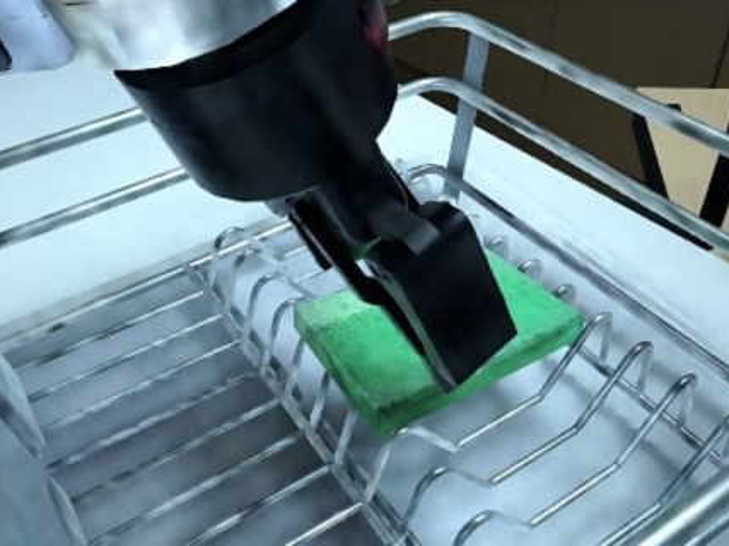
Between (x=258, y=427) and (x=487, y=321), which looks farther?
(x=258, y=427)

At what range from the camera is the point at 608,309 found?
17.10 inches

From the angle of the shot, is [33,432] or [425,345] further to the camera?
[33,432]

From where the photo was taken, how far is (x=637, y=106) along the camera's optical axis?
0.365 m

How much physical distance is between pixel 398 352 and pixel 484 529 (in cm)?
9.2

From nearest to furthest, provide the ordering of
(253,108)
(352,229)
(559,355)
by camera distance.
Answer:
(253,108)
(352,229)
(559,355)

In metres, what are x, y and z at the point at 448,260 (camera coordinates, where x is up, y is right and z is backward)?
(0.004, 0.023, -0.202)

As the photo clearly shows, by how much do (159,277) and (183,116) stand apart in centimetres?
25.9

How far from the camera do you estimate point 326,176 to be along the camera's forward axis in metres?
0.208

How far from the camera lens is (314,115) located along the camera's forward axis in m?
0.193

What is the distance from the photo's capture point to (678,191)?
85.5 centimetres

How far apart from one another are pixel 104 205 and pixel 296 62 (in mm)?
245

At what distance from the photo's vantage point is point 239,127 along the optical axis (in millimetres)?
189

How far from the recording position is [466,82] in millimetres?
470

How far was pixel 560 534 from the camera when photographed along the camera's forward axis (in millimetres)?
330

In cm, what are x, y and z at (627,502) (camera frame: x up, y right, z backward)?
(-10.6, 12.1, -34.1)

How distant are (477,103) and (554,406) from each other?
0.192 meters

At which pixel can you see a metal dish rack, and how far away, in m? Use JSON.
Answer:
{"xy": [695, 509], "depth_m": 0.198}
